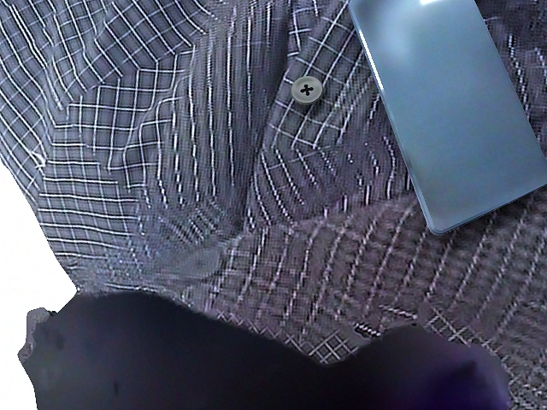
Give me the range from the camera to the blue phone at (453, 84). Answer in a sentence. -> It's about 285 millimetres away.
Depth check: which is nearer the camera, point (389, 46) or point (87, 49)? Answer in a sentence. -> The closer one is point (389, 46).
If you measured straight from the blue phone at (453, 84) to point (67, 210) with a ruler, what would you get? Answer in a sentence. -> My estimate is 285 millimetres.
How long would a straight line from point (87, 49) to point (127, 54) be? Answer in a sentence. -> My estimate is 32 millimetres.
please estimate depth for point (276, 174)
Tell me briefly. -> Roughly 319 millimetres.
